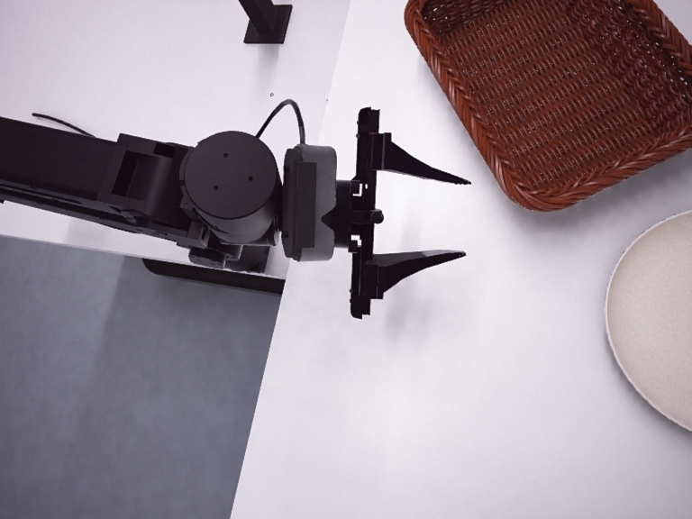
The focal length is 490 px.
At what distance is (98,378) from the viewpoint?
145.0 cm

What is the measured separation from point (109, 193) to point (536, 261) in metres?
0.394

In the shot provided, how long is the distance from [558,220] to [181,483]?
1220mm

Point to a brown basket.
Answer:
(673, 136)

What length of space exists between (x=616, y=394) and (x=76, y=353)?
149.7 cm

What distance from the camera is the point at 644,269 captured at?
463mm

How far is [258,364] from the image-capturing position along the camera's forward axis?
1.341 metres

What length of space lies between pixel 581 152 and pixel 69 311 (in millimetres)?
1533

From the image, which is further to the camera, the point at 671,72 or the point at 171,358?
the point at 171,358

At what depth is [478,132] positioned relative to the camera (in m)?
0.470

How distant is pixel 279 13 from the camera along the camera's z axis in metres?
0.669

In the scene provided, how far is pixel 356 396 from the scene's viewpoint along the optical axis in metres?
0.505

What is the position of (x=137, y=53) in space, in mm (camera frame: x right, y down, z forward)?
(-306, -302, 723)

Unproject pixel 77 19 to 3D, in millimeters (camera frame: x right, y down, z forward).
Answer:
(-421, -376, 772)

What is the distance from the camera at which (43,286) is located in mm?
1583

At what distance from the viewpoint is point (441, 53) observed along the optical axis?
0.500 metres

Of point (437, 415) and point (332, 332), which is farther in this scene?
point (332, 332)
